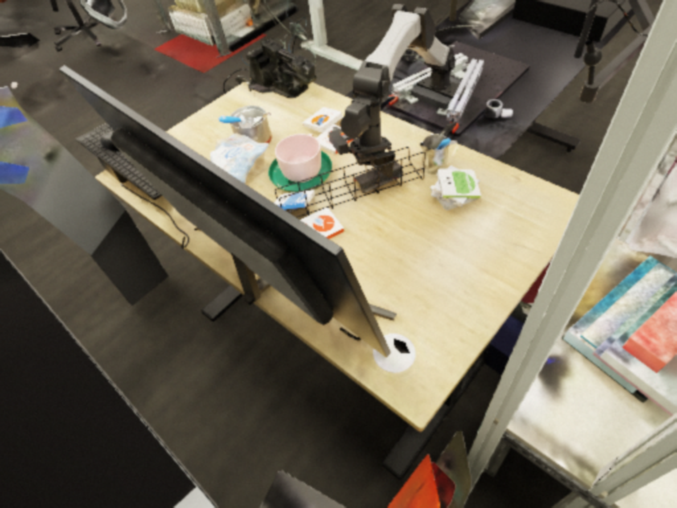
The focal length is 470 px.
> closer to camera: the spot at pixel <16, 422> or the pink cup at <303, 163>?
The spot at pixel <16, 422>.
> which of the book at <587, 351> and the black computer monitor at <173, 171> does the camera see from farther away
The book.
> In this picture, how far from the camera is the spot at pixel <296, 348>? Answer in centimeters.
186.2 centimetres.
